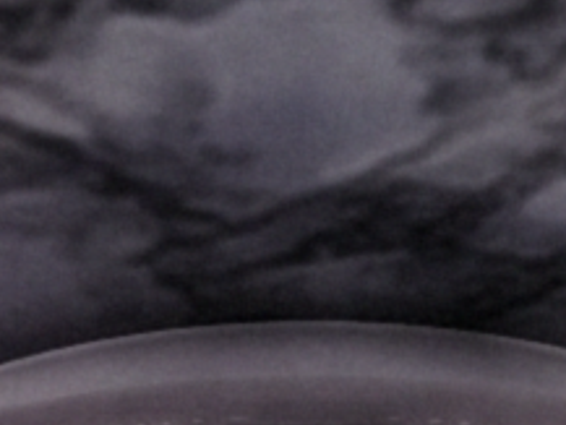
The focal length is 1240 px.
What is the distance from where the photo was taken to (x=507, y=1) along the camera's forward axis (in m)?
0.10

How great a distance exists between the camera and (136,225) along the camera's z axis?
0.399 ft

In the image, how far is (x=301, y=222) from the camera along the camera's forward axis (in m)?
0.12

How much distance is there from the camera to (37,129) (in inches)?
4.52

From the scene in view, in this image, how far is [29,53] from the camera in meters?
0.11

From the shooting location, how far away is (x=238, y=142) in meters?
0.11

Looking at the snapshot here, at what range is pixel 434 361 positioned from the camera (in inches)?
4.57

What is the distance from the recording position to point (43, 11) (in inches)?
4.21

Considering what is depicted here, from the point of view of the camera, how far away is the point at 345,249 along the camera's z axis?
122 mm
